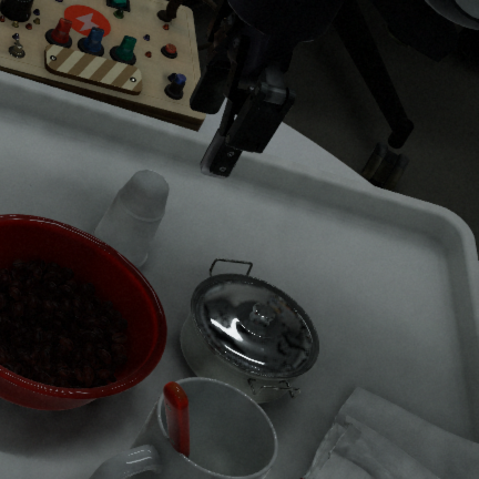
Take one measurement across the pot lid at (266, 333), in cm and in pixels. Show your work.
Actual span ~ 9.4 cm
Edges: (195, 298), (313, 357)
Span in pixels = sqrt((313 - 195)**2 + (357 - 298)**2) = 132 px
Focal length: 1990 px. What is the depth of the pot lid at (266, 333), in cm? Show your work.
Distance = focal length * actual span / span in pixels = 1990 * 9.4 / 132 = 141.7 cm
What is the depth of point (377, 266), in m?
1.573
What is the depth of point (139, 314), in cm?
136.4
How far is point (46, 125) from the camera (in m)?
1.547
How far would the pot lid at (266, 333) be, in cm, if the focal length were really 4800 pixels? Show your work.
Distance = focal length * actual span / span in pixels = 4800 * 9.4 / 132 = 341.8 cm
